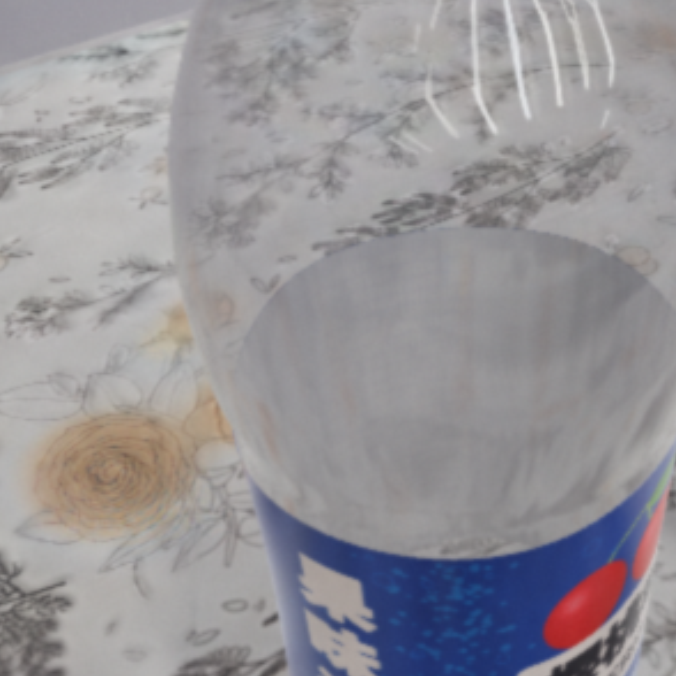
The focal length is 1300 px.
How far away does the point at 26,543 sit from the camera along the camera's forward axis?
329 mm

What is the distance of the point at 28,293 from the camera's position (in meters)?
0.39

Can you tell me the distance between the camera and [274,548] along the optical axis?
166mm

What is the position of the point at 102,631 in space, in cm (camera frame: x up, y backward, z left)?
(-6.9, -30.9, 5.5)

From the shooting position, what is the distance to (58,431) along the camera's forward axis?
35.4cm

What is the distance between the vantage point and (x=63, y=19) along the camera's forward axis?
526 mm

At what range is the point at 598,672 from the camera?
177mm

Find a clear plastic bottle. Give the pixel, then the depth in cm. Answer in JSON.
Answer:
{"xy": [396, 341], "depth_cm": 11.8}

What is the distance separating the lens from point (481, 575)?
149 millimetres

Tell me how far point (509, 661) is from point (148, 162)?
0.970ft

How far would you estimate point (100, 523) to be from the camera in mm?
331

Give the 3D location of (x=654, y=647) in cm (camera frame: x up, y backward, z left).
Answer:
(-7.2, -29.2, -7.3)
